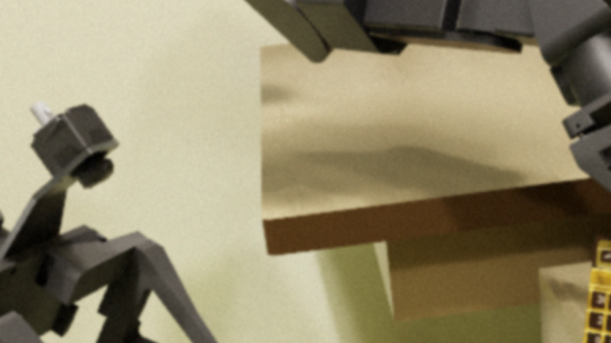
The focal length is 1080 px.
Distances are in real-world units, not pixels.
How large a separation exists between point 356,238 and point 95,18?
2.839ft

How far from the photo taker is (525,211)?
3.221 feet

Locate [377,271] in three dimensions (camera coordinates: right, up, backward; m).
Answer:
(0.124, -0.173, -1.854)

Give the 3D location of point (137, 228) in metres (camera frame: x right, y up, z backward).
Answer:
(-0.282, -0.097, -1.813)

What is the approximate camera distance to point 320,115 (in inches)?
50.77

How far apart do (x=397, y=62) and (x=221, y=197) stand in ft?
1.458

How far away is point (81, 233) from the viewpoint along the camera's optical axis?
54.3 cm

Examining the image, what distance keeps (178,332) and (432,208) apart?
0.991 meters

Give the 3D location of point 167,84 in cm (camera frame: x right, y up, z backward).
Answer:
(-22.1, 14.0, -173.9)

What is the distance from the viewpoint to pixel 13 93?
1.734 metres

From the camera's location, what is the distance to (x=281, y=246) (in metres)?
0.983

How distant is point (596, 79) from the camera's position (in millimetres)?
714

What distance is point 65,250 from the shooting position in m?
0.519

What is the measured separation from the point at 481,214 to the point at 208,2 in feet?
2.762

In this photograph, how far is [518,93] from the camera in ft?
4.181

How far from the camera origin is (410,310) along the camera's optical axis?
3.458 ft

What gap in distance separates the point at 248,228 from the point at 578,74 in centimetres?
114.3
